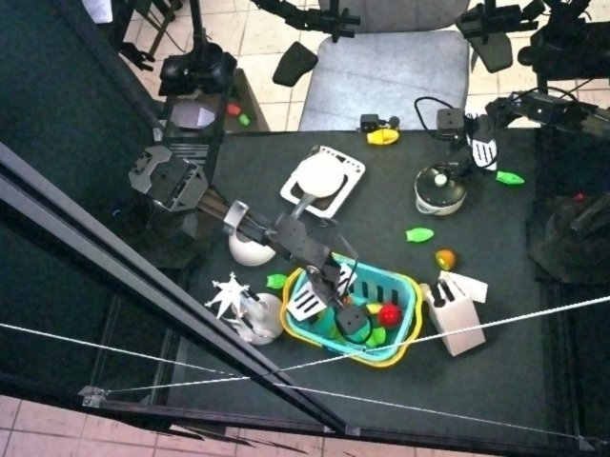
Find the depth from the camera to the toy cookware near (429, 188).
4.0 ft
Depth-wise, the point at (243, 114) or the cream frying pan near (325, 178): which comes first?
the cream frying pan near (325, 178)
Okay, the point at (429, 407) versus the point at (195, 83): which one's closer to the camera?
the point at (429, 407)
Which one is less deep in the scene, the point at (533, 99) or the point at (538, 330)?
the point at (533, 99)
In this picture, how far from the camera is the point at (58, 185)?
4.1 ft
